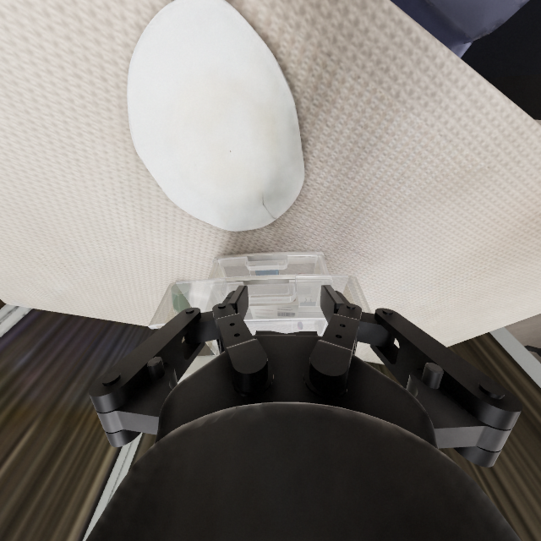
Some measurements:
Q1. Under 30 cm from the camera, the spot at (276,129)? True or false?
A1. true

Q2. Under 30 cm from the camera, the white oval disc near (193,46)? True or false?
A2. true

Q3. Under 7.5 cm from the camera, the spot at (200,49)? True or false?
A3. false

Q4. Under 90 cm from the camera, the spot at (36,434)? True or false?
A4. true

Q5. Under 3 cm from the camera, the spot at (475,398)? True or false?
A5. false

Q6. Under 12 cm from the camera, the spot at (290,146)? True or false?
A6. false

